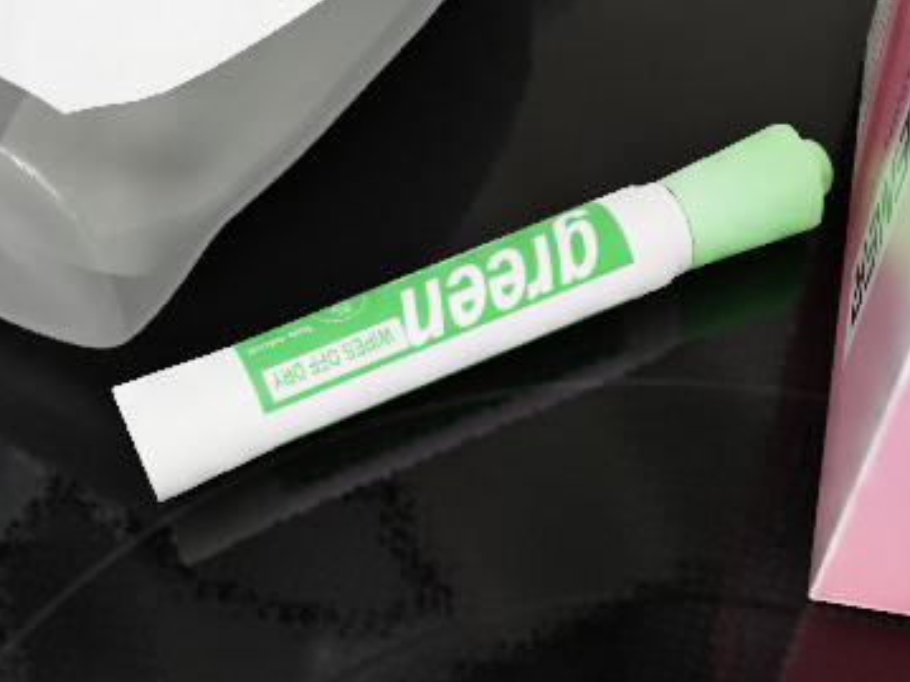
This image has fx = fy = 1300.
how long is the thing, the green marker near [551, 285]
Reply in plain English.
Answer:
Tip to tip, the green marker near [551, 285] measures about 9.3 cm.
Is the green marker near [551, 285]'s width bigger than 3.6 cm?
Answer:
no
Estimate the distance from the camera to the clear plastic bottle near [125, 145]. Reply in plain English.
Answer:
The clear plastic bottle near [125, 145] has a depth from the camera of 18.9 cm.
